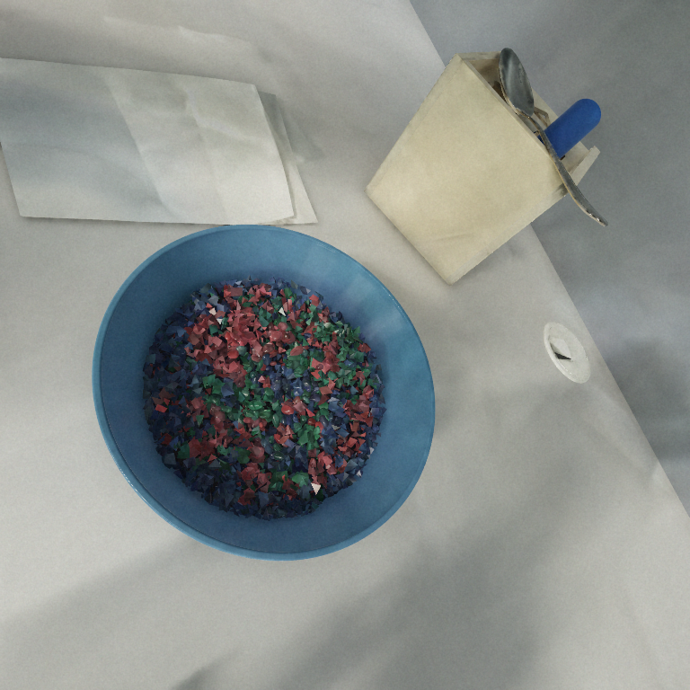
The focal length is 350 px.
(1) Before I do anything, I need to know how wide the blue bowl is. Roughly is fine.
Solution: Approximately 17 cm
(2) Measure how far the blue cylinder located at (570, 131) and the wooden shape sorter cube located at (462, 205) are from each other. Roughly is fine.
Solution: Approximately 10 cm
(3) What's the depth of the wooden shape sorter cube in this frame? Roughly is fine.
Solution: Approximately 33 cm
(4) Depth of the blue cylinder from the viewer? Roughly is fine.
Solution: Approximately 30 cm
